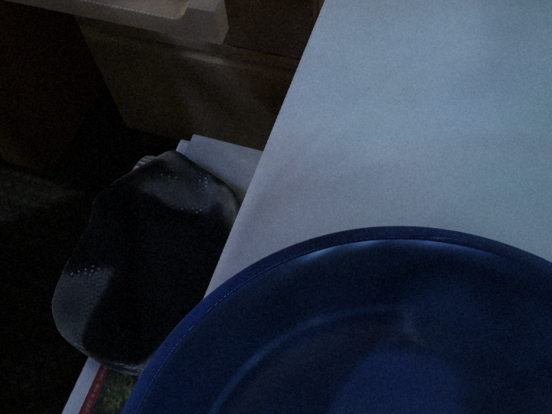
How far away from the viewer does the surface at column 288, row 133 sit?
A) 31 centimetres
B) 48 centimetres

A

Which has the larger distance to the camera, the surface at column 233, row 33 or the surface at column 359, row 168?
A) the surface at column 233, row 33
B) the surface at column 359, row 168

A

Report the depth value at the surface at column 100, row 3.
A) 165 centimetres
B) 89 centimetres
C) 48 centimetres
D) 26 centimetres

C

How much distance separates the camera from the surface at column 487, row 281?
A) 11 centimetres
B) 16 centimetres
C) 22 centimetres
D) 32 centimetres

C

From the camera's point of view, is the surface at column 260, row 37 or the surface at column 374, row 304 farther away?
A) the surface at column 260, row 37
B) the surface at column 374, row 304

A

